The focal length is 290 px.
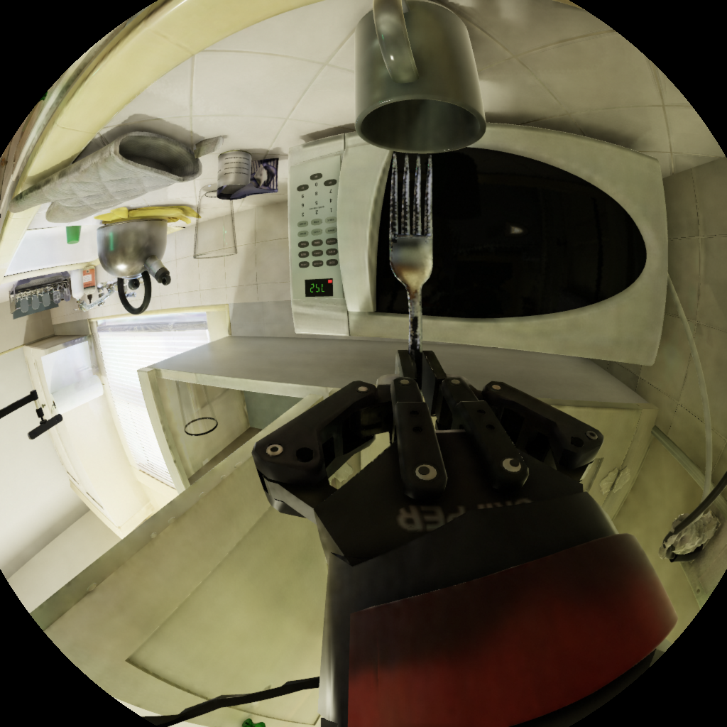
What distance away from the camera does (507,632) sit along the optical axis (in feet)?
0.066

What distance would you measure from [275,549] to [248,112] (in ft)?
1.600

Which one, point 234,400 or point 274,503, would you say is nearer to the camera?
point 274,503

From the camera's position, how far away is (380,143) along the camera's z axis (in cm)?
15.8

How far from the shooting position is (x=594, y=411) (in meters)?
0.283

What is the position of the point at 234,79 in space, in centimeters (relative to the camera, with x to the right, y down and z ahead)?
(-11.2, -24.6, 14.3)

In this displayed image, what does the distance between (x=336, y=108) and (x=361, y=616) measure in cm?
36.7

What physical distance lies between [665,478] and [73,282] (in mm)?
1933

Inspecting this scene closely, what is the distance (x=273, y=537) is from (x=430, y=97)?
0.396 m

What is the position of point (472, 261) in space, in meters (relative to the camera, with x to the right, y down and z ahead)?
(0.108, -0.101, 0.259)

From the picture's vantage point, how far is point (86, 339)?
1012 millimetres

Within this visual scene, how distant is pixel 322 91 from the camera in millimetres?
188

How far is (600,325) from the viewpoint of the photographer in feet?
0.735

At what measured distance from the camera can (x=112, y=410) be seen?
3.809 ft

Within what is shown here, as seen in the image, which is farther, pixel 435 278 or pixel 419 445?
pixel 435 278

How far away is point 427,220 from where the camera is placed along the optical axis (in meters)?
0.150

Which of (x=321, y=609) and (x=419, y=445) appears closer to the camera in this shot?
(x=419, y=445)

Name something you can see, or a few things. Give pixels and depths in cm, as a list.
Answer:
- mug [405, 92]: 9.6 cm
- kettle [117, 256]: 43.2 cm
- grey oven mitt [130, 179]: 20.6 cm
- window blind [139, 346]: 93.3 cm
- clear glass container [217, 238]: 43.0 cm
- fork [407, 252]: 15.8 cm
